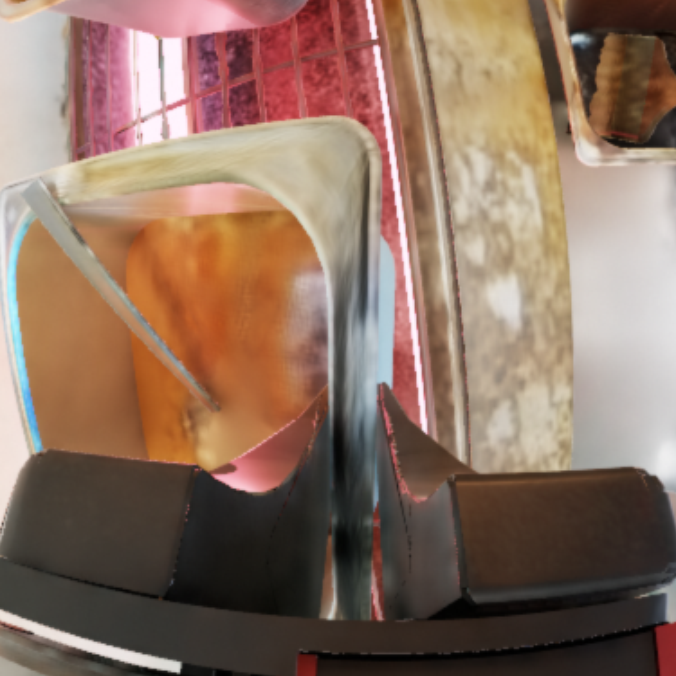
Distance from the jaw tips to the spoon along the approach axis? 22 millimeters
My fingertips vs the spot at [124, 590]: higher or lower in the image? Higher
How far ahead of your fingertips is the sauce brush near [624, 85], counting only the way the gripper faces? 284 millimeters
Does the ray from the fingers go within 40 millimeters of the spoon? No
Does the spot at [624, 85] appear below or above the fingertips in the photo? Above
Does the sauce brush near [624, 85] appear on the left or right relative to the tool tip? Right
